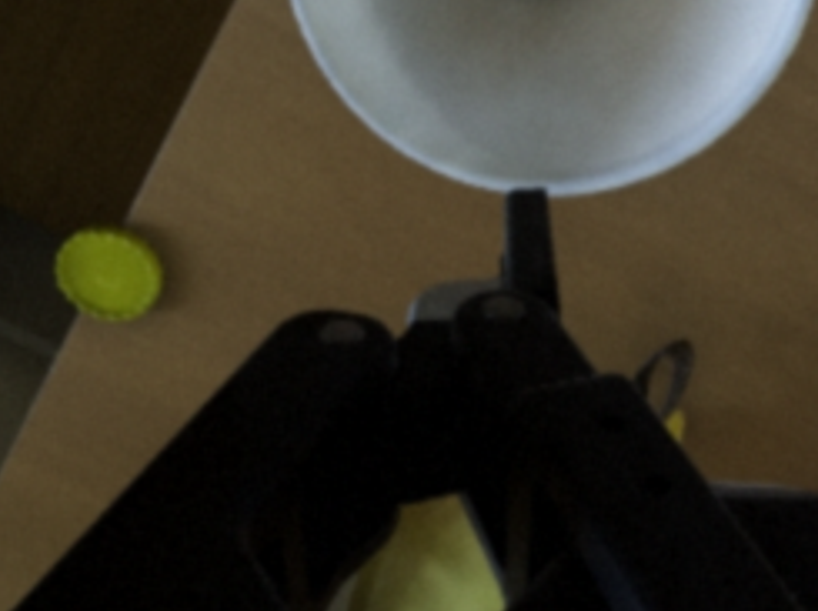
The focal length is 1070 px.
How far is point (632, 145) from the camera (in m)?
0.206
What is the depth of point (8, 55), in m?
1.089
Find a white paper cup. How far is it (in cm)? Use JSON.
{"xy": [599, 71], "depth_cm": 23.8}
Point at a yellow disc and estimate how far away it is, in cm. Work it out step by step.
Pixel: (101, 262)
Opposite edges: (57, 273), (159, 273)
Size in pixels = 159 - 57 = 102 px
Actual size ≈ 3.4 cm
Depth = focal length * actual size / size in pixels = 1070 * 3.4 / 102 = 35.7 cm
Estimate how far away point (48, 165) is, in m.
1.145
